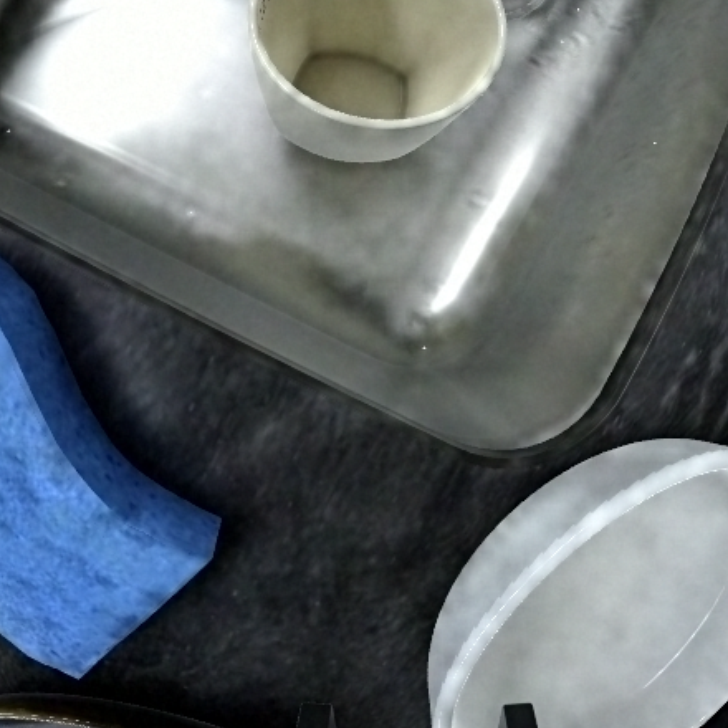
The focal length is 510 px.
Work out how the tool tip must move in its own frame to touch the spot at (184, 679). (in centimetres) The gripper should go 8.1 centimetres left, 3.1 centimetres down and 3.4 centimetres forward.
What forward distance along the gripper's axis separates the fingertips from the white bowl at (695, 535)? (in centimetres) 6.3 centimetres more.
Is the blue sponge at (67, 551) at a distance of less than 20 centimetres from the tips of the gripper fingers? Yep.
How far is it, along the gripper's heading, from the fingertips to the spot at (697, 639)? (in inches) 2.1 inches ahead.
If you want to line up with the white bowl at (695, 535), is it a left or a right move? The white bowl at (695, 535)? right.
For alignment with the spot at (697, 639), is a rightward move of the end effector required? Yep.
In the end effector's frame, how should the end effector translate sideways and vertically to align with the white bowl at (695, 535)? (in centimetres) It's 10.4 centimetres right and 1.1 centimetres up.
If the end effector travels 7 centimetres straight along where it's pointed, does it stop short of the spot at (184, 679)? Nope.
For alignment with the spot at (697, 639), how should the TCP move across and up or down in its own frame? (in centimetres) You'd move 11.4 centimetres right and 3.6 centimetres down.
